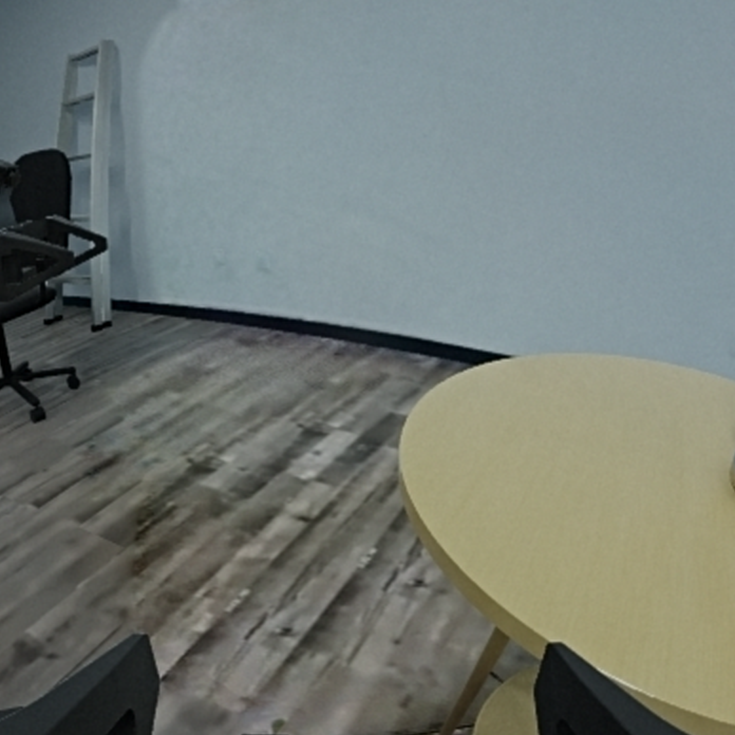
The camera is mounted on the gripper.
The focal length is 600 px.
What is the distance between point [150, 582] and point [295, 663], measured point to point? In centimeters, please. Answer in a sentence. I'd say 45.5 centimeters.
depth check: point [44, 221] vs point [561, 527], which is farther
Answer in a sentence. Point [44, 221] is the farther one.
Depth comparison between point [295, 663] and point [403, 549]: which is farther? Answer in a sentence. I'd go with point [403, 549].
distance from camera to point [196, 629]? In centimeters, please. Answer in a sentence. Its depth is about 119.1 centimeters.
